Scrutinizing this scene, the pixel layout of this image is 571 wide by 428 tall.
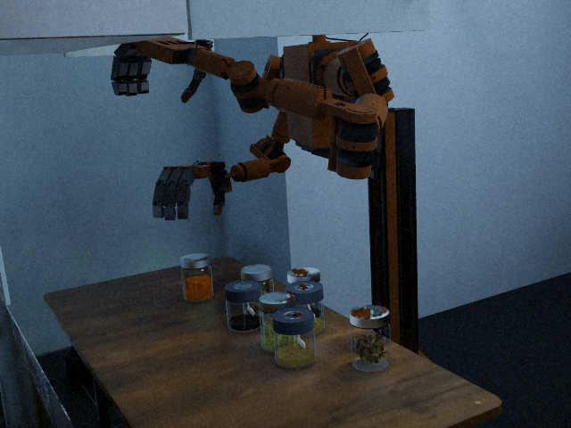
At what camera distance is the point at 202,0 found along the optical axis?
108.4 centimetres

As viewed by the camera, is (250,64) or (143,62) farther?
(143,62)

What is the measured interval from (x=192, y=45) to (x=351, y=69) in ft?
1.276

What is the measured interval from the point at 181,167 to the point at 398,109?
0.703 meters

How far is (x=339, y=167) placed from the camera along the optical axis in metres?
1.448

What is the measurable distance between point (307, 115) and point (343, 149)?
11.1 cm

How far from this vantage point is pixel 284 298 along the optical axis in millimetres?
1510

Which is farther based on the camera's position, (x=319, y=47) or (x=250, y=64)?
(x=319, y=47)

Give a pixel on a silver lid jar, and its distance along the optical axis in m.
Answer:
[199, 283], 1.847 m

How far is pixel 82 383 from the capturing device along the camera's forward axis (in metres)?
3.024

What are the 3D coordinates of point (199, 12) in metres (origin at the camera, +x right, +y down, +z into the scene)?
(-0.137, -0.319, 1.086)

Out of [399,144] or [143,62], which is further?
[399,144]

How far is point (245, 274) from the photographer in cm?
170.5

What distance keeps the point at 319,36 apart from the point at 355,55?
450 mm

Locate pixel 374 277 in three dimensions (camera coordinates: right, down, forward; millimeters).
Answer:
(302, 217, 2330)

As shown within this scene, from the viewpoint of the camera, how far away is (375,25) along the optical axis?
1211 mm

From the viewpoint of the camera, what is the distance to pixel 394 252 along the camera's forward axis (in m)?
2.193

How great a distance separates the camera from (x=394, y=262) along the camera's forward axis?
7.219 ft
